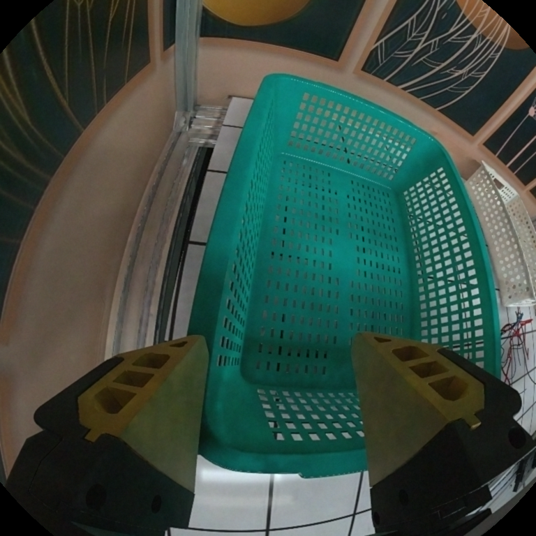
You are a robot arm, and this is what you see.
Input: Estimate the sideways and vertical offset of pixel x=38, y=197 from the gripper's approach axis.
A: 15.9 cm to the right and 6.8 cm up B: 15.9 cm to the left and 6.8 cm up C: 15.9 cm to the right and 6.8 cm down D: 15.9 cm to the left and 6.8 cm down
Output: B
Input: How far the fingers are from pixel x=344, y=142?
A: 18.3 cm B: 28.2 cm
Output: B
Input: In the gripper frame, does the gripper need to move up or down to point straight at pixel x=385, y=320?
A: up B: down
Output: B
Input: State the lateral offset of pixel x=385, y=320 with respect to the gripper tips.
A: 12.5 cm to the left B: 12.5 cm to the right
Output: B
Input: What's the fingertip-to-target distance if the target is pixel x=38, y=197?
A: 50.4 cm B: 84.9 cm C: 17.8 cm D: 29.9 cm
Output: C
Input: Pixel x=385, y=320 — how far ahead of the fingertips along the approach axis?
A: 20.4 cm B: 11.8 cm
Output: B
